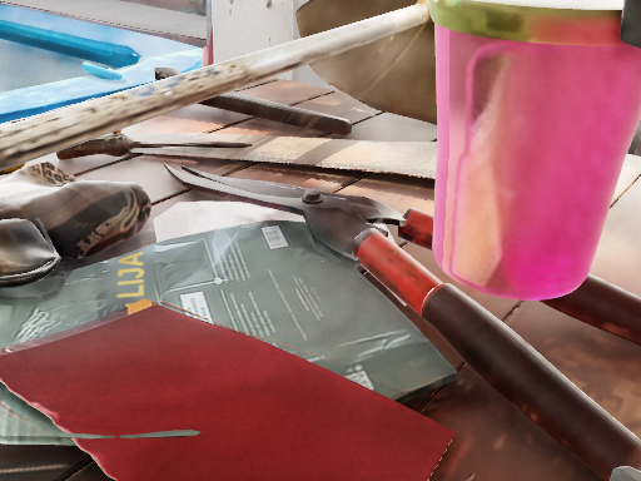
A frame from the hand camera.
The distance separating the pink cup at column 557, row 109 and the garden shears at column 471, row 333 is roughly 152mm.
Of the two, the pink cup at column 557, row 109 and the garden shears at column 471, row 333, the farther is the garden shears.
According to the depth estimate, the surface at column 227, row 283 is 455mm from the camera.
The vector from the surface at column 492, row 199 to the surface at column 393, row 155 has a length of 389mm.
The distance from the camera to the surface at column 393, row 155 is 666mm.
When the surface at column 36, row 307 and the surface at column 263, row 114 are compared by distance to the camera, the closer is the surface at column 36, row 307.
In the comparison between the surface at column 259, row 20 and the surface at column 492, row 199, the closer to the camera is the surface at column 492, row 199.
